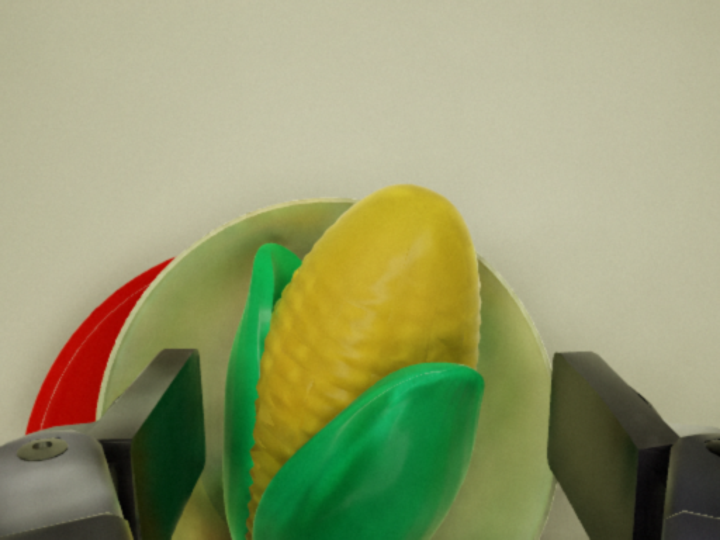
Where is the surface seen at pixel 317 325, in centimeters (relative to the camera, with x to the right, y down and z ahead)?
(-0.7, 0.9, 10.9)

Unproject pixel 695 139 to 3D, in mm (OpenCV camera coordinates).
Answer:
(94, -36, 194)

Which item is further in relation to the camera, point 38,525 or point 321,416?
point 321,416

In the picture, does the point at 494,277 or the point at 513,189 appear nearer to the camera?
the point at 494,277

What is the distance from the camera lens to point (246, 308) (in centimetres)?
12.3

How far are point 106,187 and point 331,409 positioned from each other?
0.309ft

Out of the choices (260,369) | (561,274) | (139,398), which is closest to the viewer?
(139,398)

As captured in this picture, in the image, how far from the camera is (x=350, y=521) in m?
0.10

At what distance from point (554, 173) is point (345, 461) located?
11.3cm

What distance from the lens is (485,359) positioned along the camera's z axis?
143 millimetres

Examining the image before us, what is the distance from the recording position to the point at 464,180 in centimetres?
18.1

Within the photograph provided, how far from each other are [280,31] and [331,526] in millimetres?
134

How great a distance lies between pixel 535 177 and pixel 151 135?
100 mm

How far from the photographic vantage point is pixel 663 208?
0.611ft

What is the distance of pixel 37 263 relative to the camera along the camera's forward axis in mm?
161

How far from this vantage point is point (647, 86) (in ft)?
0.65

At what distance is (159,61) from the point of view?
18.1 centimetres

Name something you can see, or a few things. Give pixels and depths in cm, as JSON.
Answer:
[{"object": "toy corn cob", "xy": [360, 446], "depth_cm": 10.3}]
